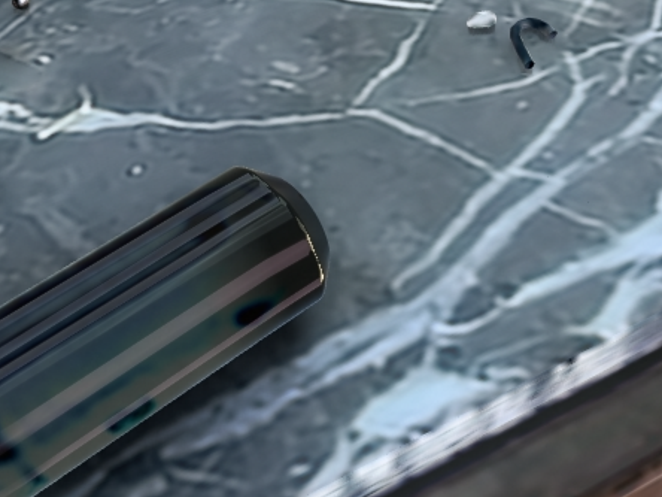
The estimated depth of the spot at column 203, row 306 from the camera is 10 centimeters.
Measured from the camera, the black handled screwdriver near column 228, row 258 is 10 centimeters away.
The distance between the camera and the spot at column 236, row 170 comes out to 11 centimeters.
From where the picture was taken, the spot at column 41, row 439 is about 10 centimeters away.
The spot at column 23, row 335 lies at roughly 10 centimeters from the camera.
